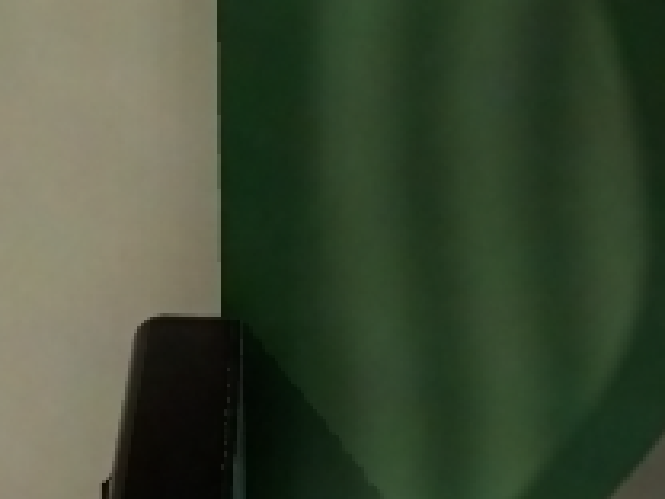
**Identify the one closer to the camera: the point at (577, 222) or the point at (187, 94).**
The point at (577, 222)

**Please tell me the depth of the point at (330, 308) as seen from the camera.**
6.1 inches

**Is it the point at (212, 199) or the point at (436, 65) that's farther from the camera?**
The point at (212, 199)

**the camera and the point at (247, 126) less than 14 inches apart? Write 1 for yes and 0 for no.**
1

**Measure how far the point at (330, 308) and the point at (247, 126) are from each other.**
0.5 inches

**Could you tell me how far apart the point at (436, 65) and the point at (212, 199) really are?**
2.0 inches

